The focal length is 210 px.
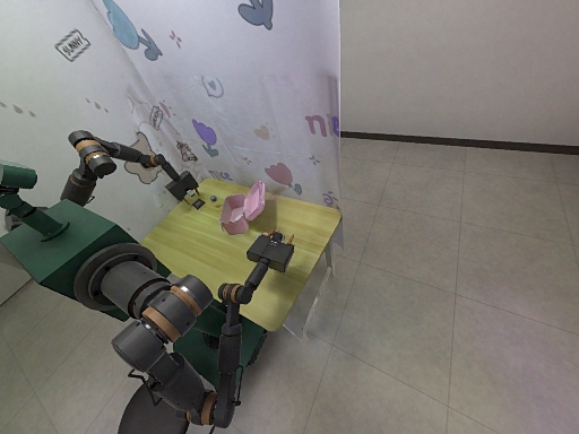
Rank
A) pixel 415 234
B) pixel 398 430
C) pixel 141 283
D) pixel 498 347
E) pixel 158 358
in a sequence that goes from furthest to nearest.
pixel 415 234, pixel 498 347, pixel 398 430, pixel 141 283, pixel 158 358

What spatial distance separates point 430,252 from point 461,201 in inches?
23.20

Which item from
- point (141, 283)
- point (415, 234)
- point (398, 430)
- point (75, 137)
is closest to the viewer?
point (141, 283)

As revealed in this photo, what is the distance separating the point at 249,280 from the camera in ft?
2.016

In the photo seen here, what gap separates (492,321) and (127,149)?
2052 millimetres

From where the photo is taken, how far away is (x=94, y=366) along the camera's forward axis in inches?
59.73

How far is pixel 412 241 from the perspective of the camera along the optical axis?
1.591 meters

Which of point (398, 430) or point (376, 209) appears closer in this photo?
point (398, 430)

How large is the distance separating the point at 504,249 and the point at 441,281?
20.16 inches

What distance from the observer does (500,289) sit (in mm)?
1280

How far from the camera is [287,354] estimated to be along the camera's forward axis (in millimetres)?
1309

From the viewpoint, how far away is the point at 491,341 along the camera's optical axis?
114.2cm

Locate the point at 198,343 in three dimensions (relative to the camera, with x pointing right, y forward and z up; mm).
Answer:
(-543, 1233, -752)

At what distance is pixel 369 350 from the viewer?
4.041 ft

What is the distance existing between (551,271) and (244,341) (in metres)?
1.918

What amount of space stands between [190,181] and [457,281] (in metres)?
1.770

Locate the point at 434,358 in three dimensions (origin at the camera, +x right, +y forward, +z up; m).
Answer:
(0.807, 1.148, -0.788)

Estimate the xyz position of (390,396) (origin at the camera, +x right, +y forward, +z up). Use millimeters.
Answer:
(536, 1094, -949)

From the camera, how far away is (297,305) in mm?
1477

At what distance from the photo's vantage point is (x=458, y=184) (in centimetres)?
181.8

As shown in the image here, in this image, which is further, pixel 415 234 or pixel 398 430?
pixel 415 234

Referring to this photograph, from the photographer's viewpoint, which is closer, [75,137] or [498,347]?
[75,137]

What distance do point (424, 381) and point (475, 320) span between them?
0.473 m
